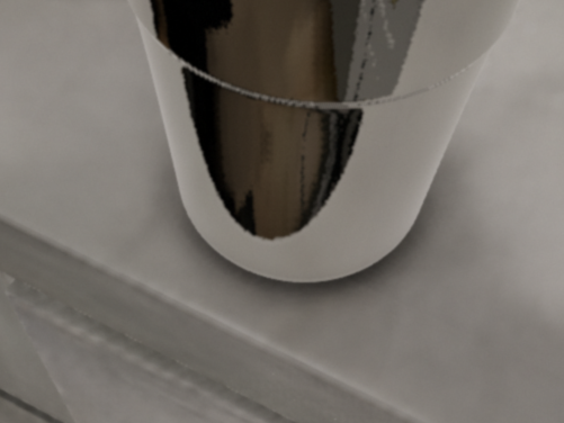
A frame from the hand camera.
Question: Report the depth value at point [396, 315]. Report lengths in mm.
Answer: 181 mm

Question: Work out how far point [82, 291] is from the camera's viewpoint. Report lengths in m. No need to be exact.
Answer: 0.20 m

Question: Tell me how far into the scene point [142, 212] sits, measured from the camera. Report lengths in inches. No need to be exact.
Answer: 8 in

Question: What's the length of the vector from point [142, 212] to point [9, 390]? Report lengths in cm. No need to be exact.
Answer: 26 cm

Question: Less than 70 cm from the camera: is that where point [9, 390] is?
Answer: yes

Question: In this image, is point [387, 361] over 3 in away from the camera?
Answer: yes

